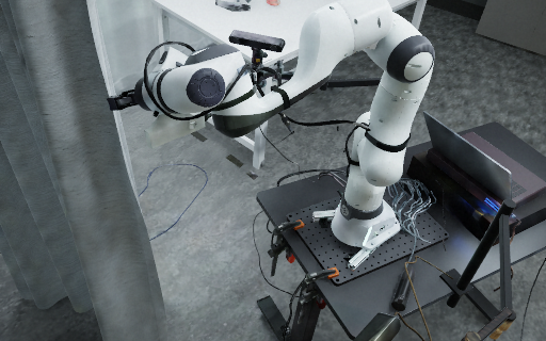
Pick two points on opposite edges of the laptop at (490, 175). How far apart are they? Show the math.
Actual size ~ 38.6 cm
Edge pixels: (428, 133), (528, 202)
Size in the image = sqrt((528 - 428)**2 + (202 - 133)**2) = 121 px
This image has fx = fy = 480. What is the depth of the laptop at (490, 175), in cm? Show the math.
Distance = focal length * actual size / size in the image = 480 * 38.6 / 121 = 153.1 cm
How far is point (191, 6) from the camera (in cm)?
289.5
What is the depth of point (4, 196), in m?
1.65
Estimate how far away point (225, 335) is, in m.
2.12
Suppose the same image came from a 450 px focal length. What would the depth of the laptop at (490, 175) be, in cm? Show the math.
Distance = focal length * actual size / size in the image = 450 * 38.6 / 121 = 143.6 cm
